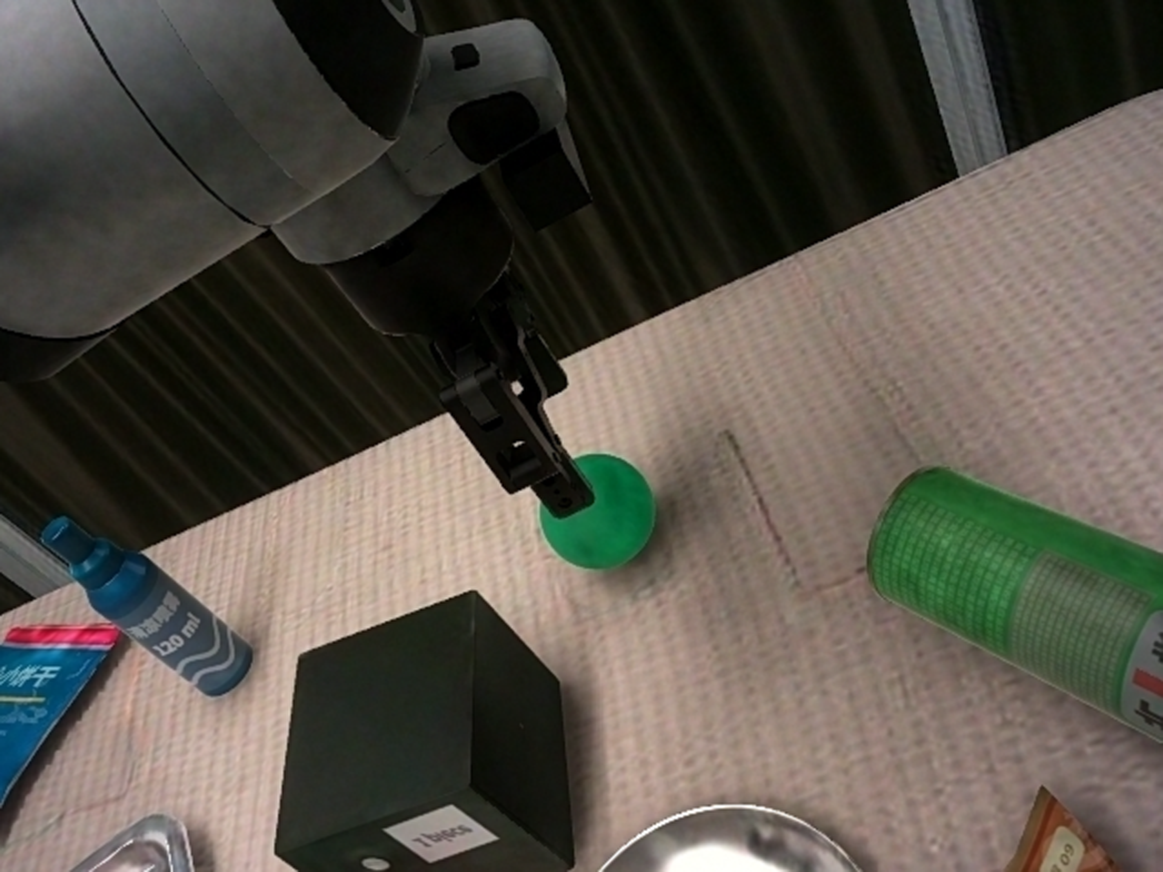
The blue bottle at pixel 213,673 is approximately 3.9 centimetres in width.
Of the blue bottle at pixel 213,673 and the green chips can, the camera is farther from the blue bottle.
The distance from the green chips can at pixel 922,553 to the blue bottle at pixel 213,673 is 43.1 centimetres.
